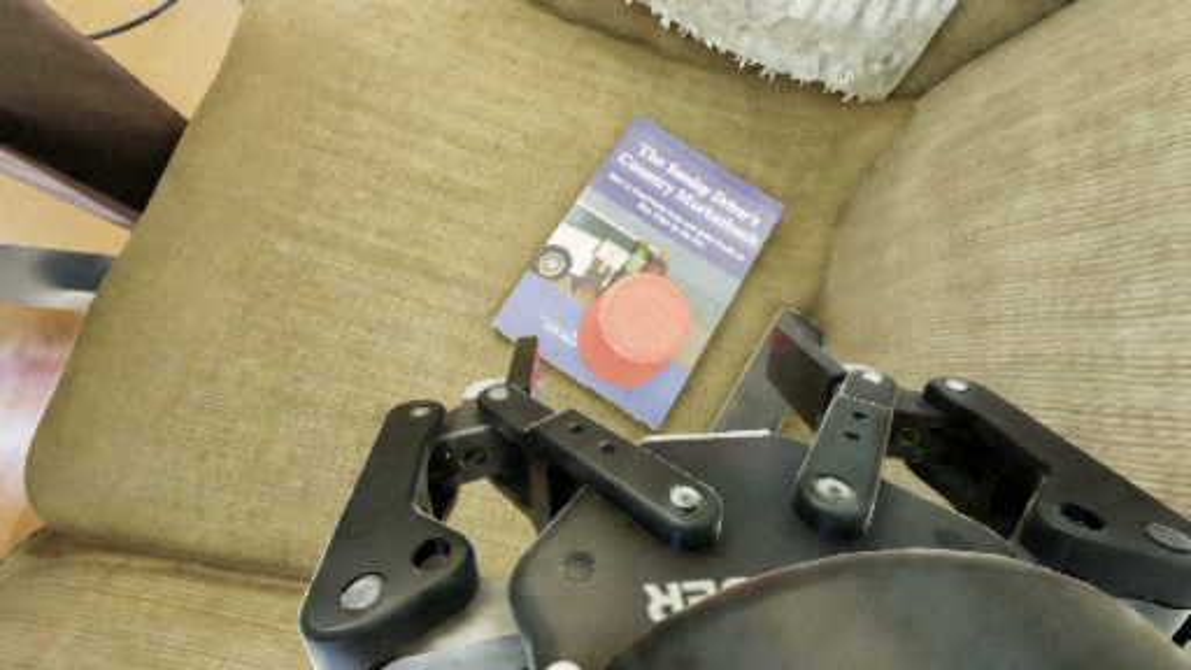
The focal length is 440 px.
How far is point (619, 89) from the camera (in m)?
0.409
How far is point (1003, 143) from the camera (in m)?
0.250
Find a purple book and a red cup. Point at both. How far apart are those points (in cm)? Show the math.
Purple book: pixel (636, 203), depth ≈ 36.9 cm
Red cup: pixel (631, 305), depth ≈ 26.6 cm
Offset in the image plane ≈ 9.5 cm
Depth offset = 36.9 - 26.6 = 10.3 cm
Straight-line distance = sqrt(offset in the image plane^2 + depth offset^2) = sqrt(9.5^2 + 10.3^2) = 14.0 cm
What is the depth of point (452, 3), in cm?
40.2
